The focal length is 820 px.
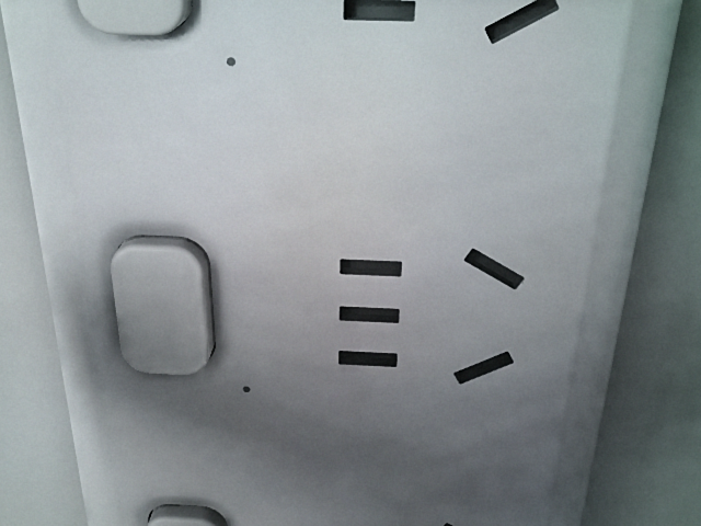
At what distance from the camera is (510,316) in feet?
0.322

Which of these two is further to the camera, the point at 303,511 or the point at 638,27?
the point at 303,511

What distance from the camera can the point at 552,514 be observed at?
0.112 metres

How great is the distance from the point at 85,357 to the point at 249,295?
0.079 feet

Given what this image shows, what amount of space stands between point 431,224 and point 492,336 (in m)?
0.017

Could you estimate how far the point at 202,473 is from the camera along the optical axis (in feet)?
0.367

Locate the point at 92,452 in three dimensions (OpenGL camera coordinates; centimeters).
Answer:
(-3.6, -2.6, -11.3)

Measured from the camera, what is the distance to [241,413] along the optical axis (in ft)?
0.350

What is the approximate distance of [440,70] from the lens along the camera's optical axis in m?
0.085

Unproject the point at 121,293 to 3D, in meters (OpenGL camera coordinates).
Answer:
(-0.027, -0.004, -0.097)

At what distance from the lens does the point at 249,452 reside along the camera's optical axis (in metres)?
0.110

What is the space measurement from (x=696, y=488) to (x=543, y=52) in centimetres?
9.3

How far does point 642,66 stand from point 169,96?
0.050m

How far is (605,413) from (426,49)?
0.256 feet

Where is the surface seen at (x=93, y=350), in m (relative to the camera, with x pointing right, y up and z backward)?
(-0.033, -0.011, -0.104)

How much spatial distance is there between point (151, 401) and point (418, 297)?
38 mm

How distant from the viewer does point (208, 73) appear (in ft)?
0.285

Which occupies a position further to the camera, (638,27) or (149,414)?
(149,414)

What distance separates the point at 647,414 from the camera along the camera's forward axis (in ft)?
0.447

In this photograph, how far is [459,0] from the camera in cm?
8.2
